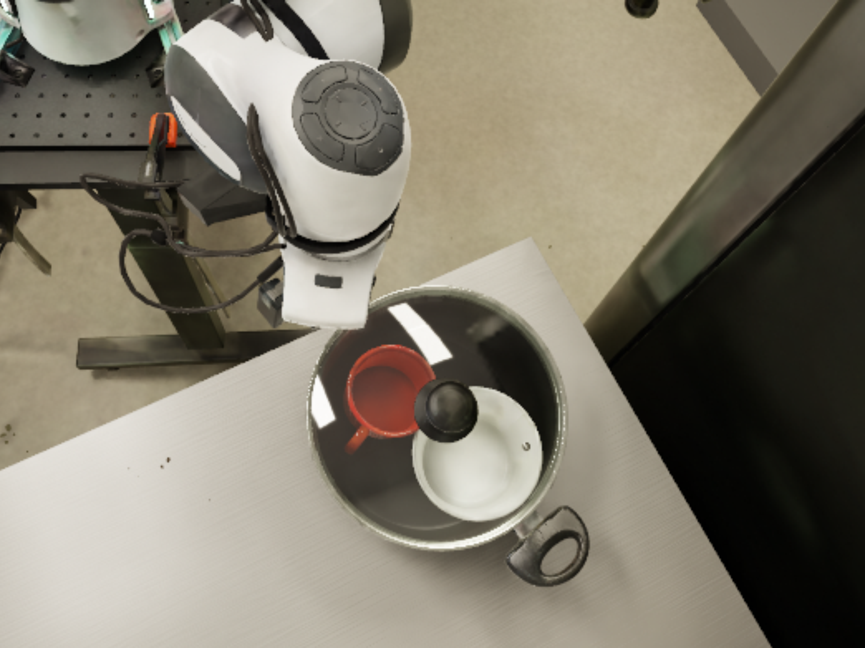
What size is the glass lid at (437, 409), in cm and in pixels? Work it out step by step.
Real span: about 24.5 cm
Edges: (437, 285), (437, 549)
Span in the image = 549 - 285 = 264 px
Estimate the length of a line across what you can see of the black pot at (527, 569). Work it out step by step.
Real span: about 8.0 cm
Edges: (517, 575), (581, 520)
Span in the image = sqrt((581 - 517)^2 + (575 - 520)^2) = 84 px
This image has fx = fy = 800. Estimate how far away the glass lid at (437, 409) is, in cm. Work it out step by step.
Distance from the camera = focal length * real span / span in the image = 800 * 24.5 / 264 = 74.2 cm
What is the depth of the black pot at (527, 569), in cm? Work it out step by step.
Distance from the camera = focal length * real span / span in the image = 800 * 8.0 / 84 = 76.2 cm
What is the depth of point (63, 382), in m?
1.775
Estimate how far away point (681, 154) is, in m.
2.121
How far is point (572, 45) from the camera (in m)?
2.205
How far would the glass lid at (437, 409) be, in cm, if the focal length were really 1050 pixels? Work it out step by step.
Distance from the camera = focal length * real span / span in the image = 1050 * 24.5 / 264 = 97.4 cm
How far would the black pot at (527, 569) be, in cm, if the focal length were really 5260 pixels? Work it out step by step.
Distance from the camera = focal length * real span / span in the image = 5260 * 8.0 / 84 = 501.0 cm
